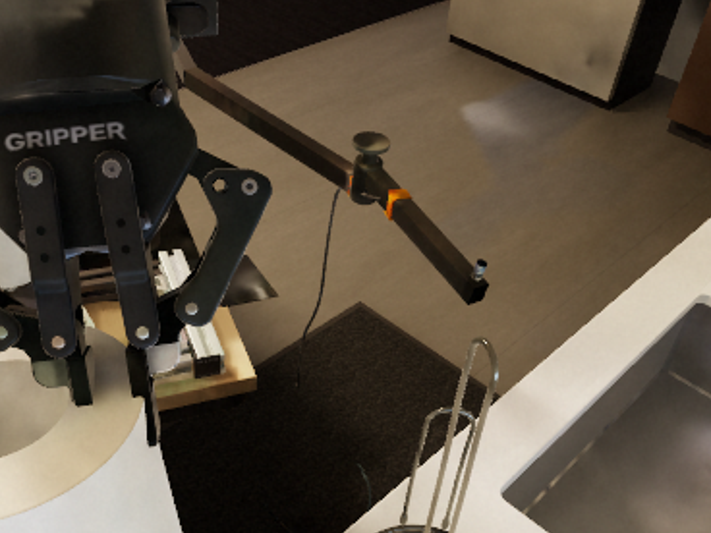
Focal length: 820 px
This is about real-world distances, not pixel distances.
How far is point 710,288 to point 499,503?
555mm
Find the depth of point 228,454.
1957mm
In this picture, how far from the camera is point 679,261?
1274mm
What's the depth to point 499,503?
877mm
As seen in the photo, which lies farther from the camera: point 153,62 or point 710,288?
Point 710,288
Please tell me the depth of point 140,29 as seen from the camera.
265mm
